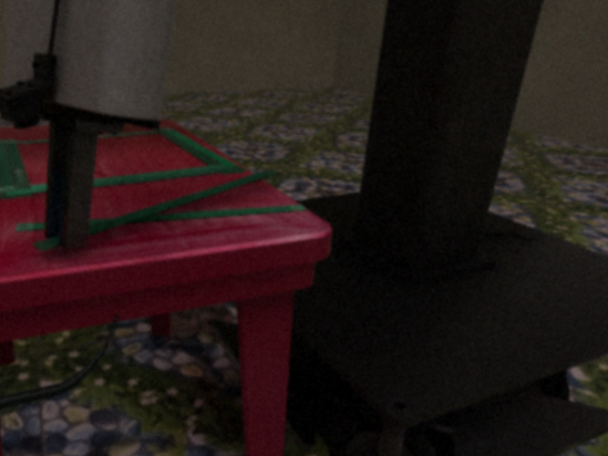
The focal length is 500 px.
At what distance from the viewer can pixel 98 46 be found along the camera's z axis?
0.927ft

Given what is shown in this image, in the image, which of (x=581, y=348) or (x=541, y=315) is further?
(x=541, y=315)

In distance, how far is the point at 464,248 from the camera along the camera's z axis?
0.805m

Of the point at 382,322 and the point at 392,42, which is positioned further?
the point at 392,42

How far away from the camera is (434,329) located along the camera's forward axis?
64.7cm

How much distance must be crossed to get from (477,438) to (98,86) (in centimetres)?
64.7

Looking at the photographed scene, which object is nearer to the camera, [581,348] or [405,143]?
[581,348]

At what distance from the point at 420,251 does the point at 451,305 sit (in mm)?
88

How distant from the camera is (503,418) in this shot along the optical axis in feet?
2.435

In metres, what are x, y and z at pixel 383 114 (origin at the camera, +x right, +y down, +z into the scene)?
(0.109, -0.163, 0.760)

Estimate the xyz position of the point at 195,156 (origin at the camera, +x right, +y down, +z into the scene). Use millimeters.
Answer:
(-145, -95, 656)

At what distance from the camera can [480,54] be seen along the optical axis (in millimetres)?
672

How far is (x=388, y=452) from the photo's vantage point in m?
0.523

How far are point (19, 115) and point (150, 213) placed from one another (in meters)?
0.146

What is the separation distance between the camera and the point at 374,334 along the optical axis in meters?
0.622

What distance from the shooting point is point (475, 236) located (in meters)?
0.807

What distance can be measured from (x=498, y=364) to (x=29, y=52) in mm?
554

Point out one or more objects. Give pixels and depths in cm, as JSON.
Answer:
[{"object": "green strip", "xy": [106, 225], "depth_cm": 38.9}]
